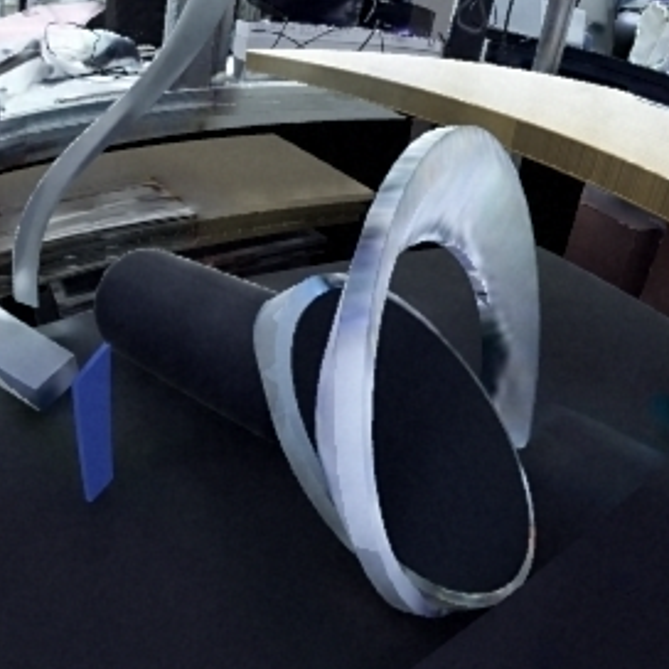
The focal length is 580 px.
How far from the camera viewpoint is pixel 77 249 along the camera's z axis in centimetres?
72.1

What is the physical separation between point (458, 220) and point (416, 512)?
0.06 metres

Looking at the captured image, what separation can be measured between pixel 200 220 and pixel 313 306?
0.73 metres

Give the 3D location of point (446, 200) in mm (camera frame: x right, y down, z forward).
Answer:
(20, -25, 105)

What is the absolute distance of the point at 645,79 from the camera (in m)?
1.01

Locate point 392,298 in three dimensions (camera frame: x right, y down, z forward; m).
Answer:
(0.012, -0.007, 0.119)

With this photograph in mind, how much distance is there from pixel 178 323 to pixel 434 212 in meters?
0.06

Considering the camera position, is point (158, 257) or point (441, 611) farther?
point (158, 257)

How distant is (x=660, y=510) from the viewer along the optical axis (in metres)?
0.11

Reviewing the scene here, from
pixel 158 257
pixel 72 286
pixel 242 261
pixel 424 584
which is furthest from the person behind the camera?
pixel 72 286

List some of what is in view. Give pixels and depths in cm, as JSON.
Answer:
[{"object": "hand controller", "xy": [387, 421], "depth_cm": 10.0}]

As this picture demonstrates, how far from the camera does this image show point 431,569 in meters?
0.09

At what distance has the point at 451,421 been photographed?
0.11m

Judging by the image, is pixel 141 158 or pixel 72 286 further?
pixel 72 286

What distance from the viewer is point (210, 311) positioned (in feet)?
0.43

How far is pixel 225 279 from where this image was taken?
0.14m

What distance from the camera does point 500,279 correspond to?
0.14 metres

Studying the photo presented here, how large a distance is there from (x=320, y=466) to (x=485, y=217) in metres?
0.07
